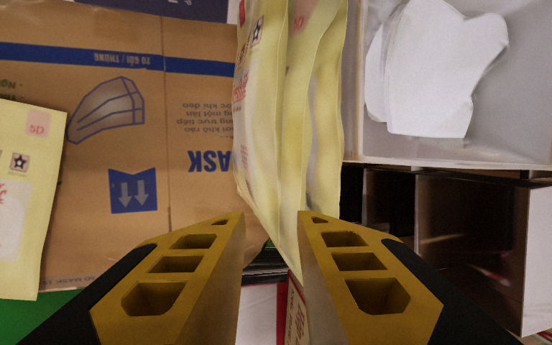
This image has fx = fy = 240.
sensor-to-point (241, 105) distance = 20.4 centimeters.
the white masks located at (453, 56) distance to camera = 22.2 centimeters.
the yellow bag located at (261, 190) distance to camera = 17.7 centimeters.
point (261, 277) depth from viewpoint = 38.7 centimeters.
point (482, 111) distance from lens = 27.3 centimeters.
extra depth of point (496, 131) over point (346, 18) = 10.4 centimeters.
